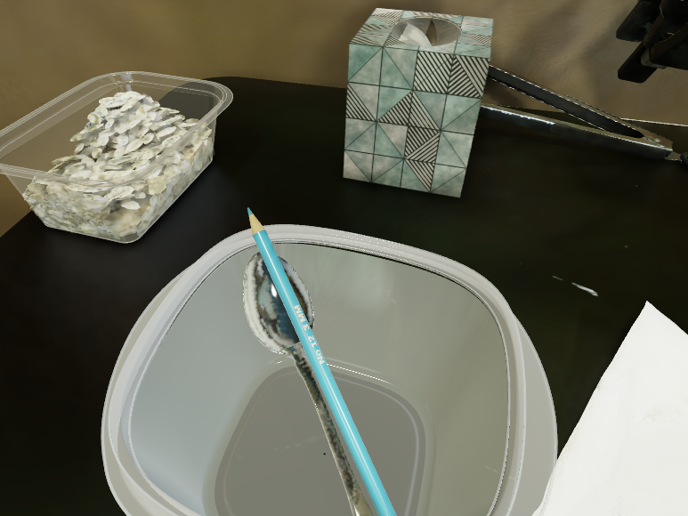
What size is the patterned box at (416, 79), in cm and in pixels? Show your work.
True size ≈ 16.5 cm
Edge pixels: (406, 188), (423, 12)
Size in pixels = √((423 - 406)² + (188 - 12)²) = 177 px
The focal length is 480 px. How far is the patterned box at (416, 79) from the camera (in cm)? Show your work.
Depth = focal length × true size / size in pixels = 480 × 16.5 / 177 = 44.7 cm
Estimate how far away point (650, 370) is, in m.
0.282
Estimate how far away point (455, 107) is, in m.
0.395
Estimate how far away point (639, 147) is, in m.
0.498
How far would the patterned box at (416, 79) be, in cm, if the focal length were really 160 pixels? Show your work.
Depth = focal length × true size / size in pixels = 160 × 16.5 / 177 = 14.9 cm
